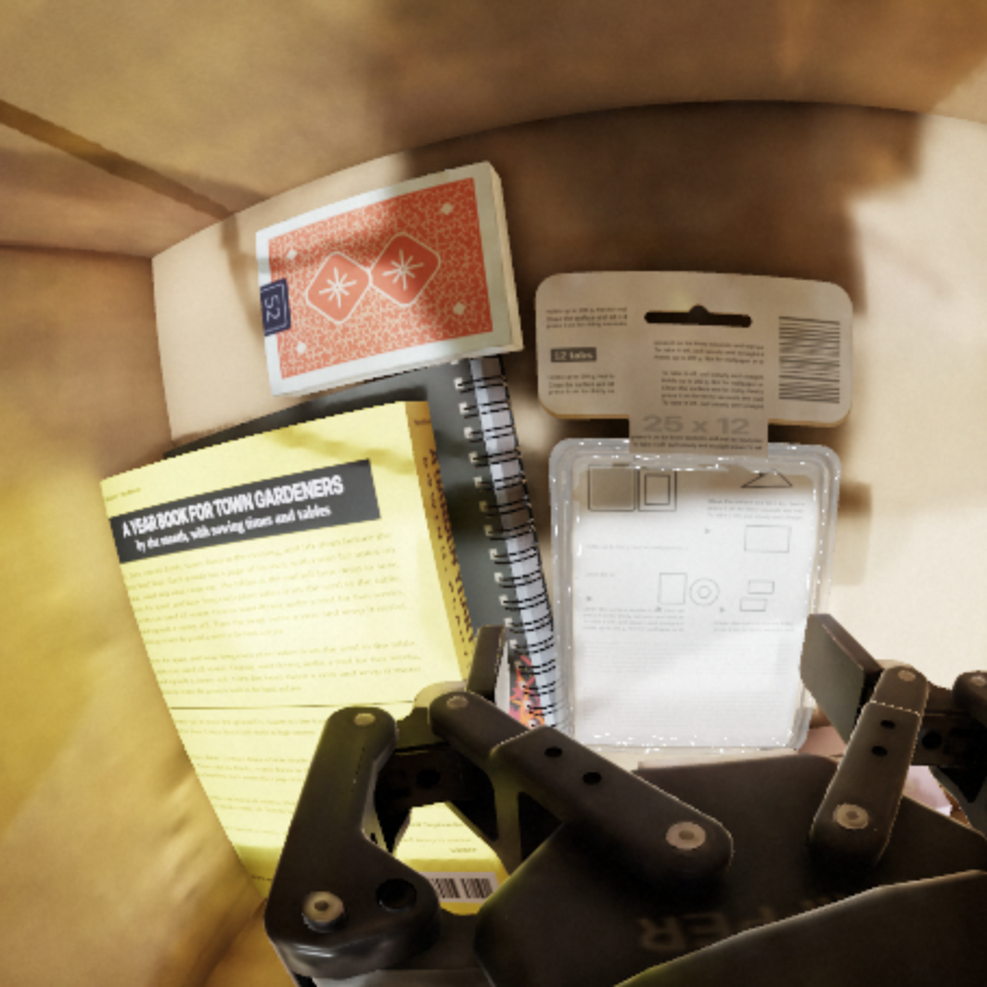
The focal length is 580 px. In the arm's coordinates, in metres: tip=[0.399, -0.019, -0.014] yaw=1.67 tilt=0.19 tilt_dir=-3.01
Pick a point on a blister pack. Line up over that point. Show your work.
Blister pack: at (680, 536)
Going straight down, the gripper lands at: (643, 615)
Offset right in the picture: about 0.011 m
Offset up in the picture: about 0.027 m
Picture right, in the arm's axes = (cos(yaw), sin(yaw)) = (cos(1.67), sin(1.67)) = (-0.099, 0.995)
Picture up, in the arm's axes = (-sin(yaw), cos(yaw)) = (-0.995, -0.099)
Move = offset right * picture right + offset up * picture up = 0.011 * (-0.099, 0.995) + 0.027 * (-0.995, -0.099) = (-0.028, 0.008) m
Target = tip + move = (0.399, -0.019) + (-0.028, 0.008) = (0.371, -0.011) m
Length of the move = sqrt((-0.028)^2 + 0.008^2) = 0.029 m
Lined up before moving (within 0.02 m)? 0.029 >= 0.02, so no
